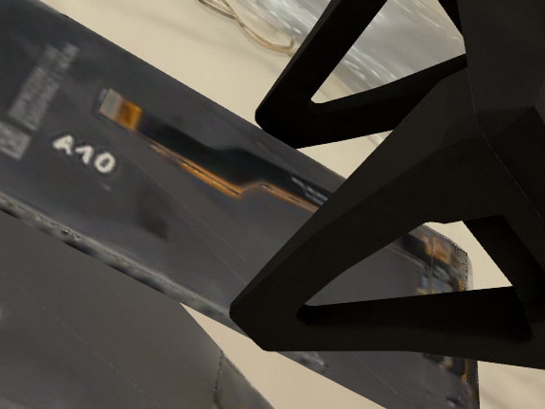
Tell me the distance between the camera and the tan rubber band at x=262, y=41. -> It's roughly 0.40 m from the lens.
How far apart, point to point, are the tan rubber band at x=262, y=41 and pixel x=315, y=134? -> I'd say 0.13 m.
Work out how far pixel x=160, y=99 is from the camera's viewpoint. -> Maybe 0.26 m.
